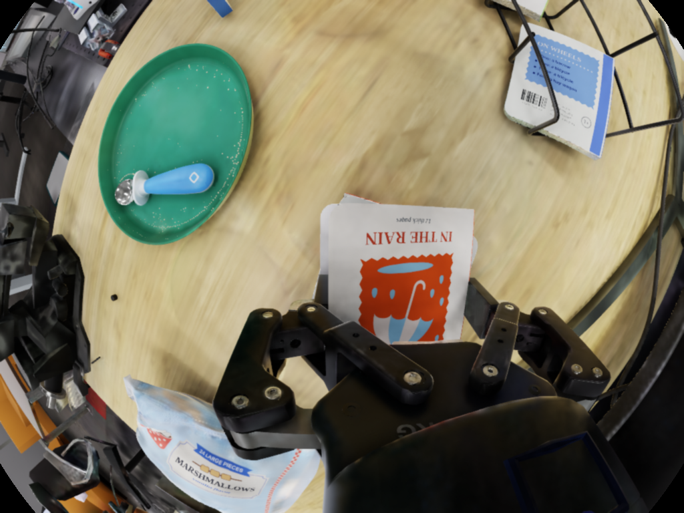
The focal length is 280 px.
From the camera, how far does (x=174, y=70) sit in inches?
7.45

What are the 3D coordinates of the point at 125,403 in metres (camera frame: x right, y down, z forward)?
(-0.324, 0.221, 0.281)

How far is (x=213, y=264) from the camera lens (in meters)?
0.222

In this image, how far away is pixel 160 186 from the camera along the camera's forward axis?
0.189 meters

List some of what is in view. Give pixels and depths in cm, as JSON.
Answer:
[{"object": "black wire rack", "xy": [622, 131], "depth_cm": 12.8}]

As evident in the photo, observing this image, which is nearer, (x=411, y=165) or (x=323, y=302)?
(x=323, y=302)

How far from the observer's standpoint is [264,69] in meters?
0.189

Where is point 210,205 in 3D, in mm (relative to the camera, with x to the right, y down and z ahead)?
(-109, -42, 207)

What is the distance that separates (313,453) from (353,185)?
23.5cm

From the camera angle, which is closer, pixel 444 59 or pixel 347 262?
pixel 347 262

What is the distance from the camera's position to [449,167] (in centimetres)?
18.9

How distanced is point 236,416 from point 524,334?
0.420ft

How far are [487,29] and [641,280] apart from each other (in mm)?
314

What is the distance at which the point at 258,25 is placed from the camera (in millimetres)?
181

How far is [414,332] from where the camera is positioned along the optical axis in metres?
0.141

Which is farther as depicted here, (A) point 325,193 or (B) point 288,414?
(A) point 325,193

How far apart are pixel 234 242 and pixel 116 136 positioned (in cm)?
18.9

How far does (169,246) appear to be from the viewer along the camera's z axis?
0.736 ft
